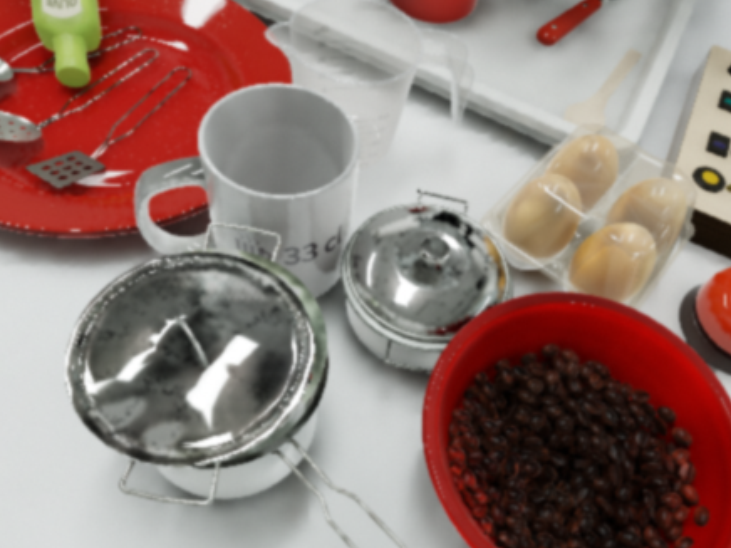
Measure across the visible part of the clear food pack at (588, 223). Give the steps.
Physical span: about 9.7 cm
Edges: (550, 278), (642, 149)
Apparent span = sqrt((642 - 550)^2 + (278 - 149)^2) = 158 px
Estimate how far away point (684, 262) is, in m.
0.431
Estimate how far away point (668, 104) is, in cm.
51.3
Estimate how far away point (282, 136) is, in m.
0.359
